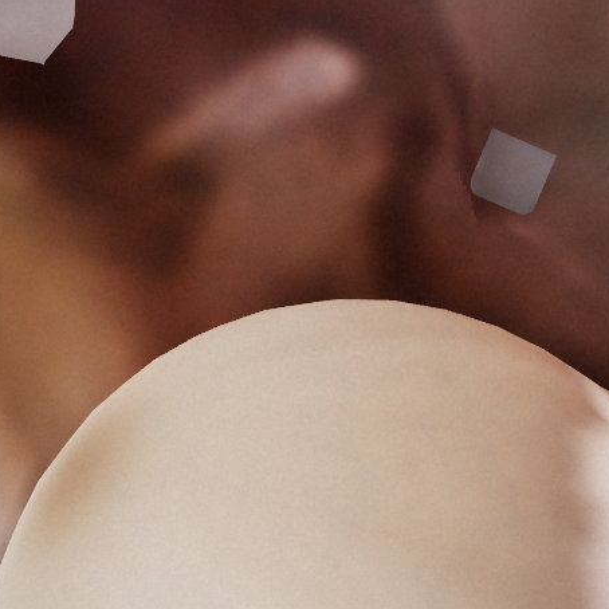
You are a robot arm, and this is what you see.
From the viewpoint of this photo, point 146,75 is 0.138 meters away.
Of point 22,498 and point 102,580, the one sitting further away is point 22,498.
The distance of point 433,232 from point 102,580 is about 0.079 meters.
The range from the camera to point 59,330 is 0.136 meters.
